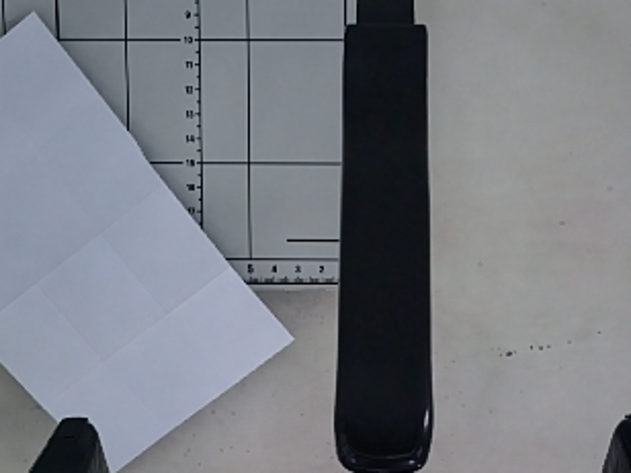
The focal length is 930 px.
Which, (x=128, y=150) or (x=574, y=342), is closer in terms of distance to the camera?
(x=128, y=150)

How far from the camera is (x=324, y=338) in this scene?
429mm

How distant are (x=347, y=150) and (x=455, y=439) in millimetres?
265

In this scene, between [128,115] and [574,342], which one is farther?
[574,342]

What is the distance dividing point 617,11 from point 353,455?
310 mm

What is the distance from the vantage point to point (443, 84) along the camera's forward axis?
16.37 inches

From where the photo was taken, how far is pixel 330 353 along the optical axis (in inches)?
16.90

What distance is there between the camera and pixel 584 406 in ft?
1.390

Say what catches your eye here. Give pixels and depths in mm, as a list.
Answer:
- white paper (13,146): 392 mm

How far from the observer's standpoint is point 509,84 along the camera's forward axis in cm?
41.4

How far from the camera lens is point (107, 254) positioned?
1.286 feet

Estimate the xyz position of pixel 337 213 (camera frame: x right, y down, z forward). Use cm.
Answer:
(0.9, -0.9, 38.8)

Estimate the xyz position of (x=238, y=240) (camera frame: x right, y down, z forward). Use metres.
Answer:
(-0.032, 0.002, 0.392)

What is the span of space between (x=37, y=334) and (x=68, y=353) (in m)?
0.015

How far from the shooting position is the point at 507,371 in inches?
16.72

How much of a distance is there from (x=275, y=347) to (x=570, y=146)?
0.159m

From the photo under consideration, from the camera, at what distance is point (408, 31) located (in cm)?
21.0
